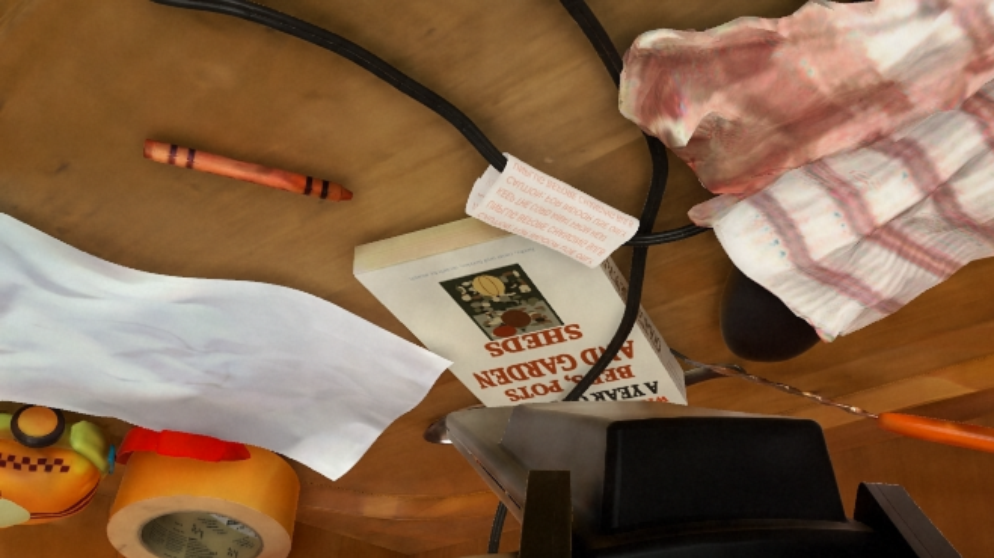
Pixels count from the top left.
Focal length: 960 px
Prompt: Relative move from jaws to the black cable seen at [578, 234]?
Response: left by 18 millimetres, then up by 13 millimetres, then forward by 240 millimetres

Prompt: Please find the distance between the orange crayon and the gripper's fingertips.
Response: approx. 286 millimetres

